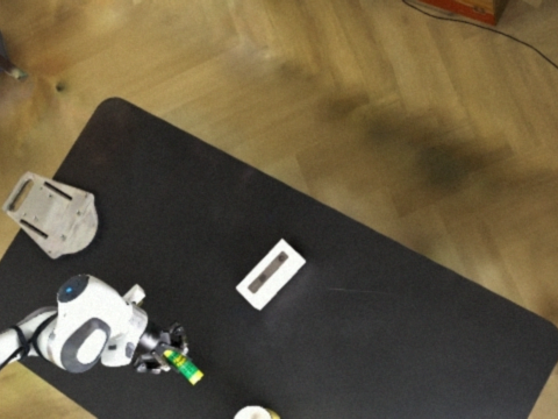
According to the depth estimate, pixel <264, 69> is 288 cm from the camera.
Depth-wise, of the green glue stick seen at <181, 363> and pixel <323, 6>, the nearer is the green glue stick seen at <181, 363>.
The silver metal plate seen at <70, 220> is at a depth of 205 cm.
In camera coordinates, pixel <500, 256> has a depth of 246 cm.
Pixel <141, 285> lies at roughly 197 cm from the camera.
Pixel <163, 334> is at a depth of 173 cm.
